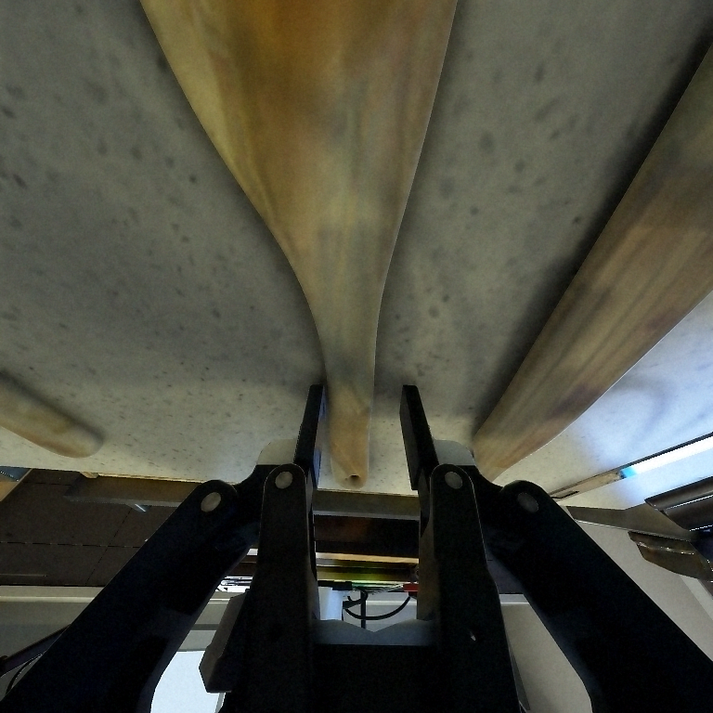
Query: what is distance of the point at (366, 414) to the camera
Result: The point at (366, 414) sits about 4.6 inches away.
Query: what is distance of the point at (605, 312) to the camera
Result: The point at (605, 312) sits about 2.9 inches away.
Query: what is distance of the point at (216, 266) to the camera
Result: The point at (216, 266) sits about 2.9 inches away.
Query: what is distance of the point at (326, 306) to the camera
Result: The point at (326, 306) sits about 3.0 inches away.
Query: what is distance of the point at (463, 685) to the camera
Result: The point at (463, 685) sits about 1.5 inches away.
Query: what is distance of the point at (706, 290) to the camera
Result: The point at (706, 290) sits about 2.7 inches away.
